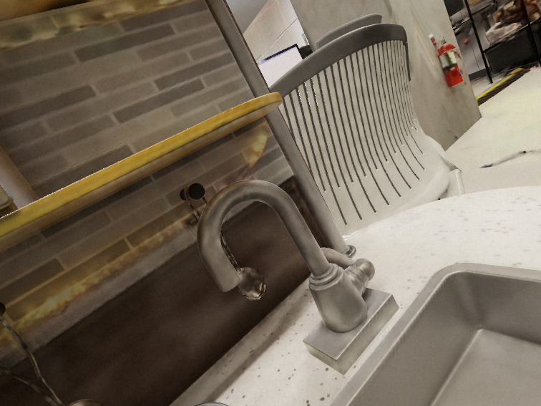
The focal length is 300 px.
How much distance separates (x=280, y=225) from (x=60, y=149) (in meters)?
0.271

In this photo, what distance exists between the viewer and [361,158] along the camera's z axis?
70.2cm

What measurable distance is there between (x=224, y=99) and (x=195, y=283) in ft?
0.747

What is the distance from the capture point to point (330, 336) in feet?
0.957

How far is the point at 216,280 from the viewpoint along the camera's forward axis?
0.824 feet

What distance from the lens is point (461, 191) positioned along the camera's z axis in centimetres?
74.4

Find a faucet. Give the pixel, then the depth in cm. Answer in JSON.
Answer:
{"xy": [210, 250], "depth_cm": 24.4}

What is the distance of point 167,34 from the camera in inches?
13.32

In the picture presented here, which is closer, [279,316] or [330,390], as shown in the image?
[330,390]

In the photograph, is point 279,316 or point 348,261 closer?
point 348,261

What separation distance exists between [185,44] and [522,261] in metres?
0.417

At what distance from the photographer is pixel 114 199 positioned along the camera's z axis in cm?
30.4

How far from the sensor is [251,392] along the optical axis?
30.0 centimetres

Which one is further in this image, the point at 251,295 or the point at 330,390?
the point at 251,295

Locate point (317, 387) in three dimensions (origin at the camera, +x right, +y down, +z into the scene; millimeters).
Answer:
(42, 164, 268)

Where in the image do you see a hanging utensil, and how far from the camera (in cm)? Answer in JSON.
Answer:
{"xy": [96, 404], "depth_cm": 25.9}

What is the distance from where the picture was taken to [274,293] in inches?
16.45

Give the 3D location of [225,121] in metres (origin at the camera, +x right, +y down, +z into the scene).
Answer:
(-0.034, -0.061, 0.224)

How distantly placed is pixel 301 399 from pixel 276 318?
132mm
